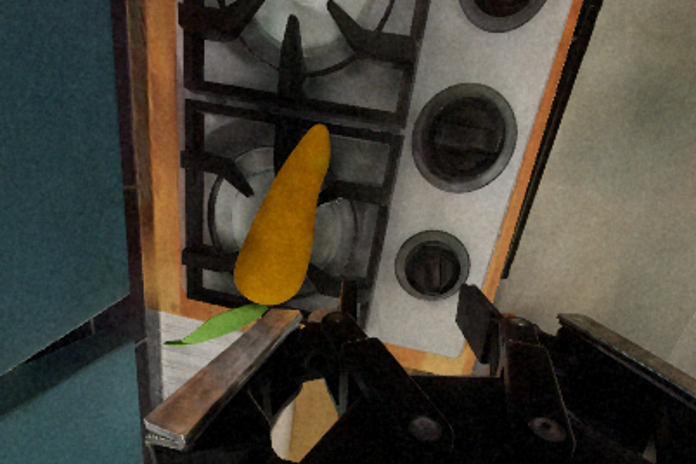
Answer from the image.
How much jaw opening does the stove knob seen at (x=421, y=262) require (centimetres)?
Answer:
About 3.6 cm.
Which one is more distant from the lens: the toy carrot seen at (x=272, y=244) or the stove knob seen at (x=421, y=262)?
Answer:
The stove knob.
